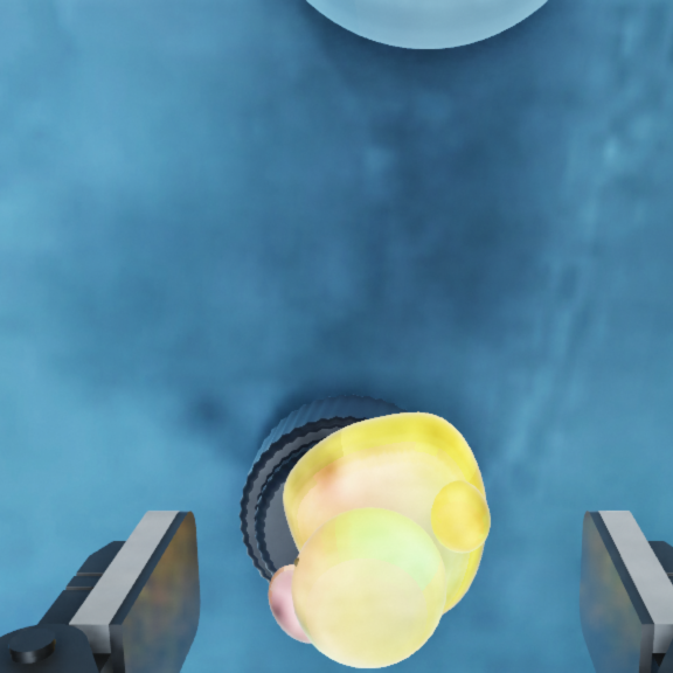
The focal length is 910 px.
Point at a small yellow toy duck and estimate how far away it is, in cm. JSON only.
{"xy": [401, 569], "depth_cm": 13.1}
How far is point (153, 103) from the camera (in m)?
0.171
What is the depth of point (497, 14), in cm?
13.6
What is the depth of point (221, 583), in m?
0.193
